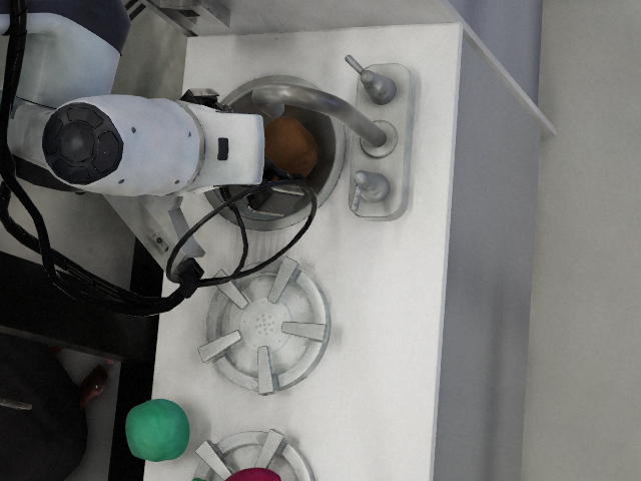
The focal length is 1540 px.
In this image, the depth of point (430, 224) is roughly 1.5m.
The scene depth at point (294, 394) is 1.5m.
Seen from the camera, point (479, 432) lies at a depth of 1.6m.
Relative to the camera, the green ball at (150, 424) sits at a depth of 1.5m.
The tap spout at (278, 95) is at a depth of 1.4m.
Seen from the camera, the tap handle at (378, 87) lies at a depth of 1.5m.
